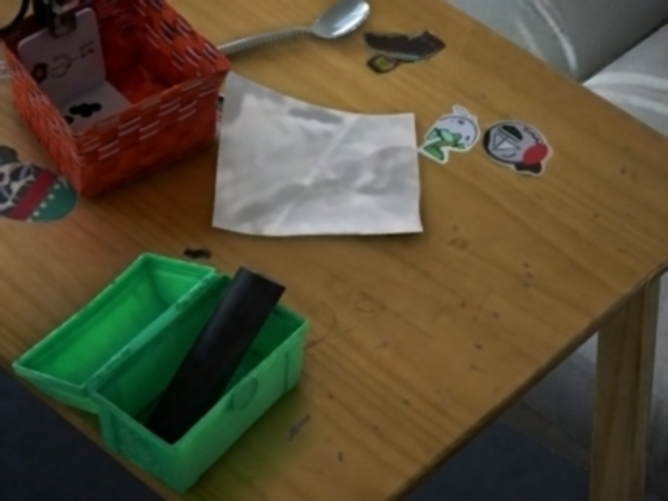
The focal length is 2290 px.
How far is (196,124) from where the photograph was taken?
1750 millimetres

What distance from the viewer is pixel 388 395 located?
161.2 centimetres

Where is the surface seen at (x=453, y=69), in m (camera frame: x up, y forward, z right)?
(0.145, 1.840, 0.096)

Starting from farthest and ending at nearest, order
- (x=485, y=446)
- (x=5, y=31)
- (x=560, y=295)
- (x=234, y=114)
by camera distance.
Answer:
(x=485, y=446) → (x=234, y=114) → (x=560, y=295) → (x=5, y=31)

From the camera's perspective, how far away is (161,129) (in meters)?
1.731

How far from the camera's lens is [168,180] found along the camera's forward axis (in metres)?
1.754

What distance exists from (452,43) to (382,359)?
340 millimetres

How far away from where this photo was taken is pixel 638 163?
176.9 cm

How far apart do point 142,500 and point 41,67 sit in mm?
593

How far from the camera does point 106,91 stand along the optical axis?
5.906 ft

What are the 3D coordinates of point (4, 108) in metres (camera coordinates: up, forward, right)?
(0.112, 1.807, -0.260)

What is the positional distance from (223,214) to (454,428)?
262mm

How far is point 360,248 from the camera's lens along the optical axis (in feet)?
5.602

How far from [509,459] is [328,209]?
593 millimetres

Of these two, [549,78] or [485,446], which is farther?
[485,446]

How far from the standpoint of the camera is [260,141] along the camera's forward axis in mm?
1780

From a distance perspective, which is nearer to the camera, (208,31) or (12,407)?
(208,31)
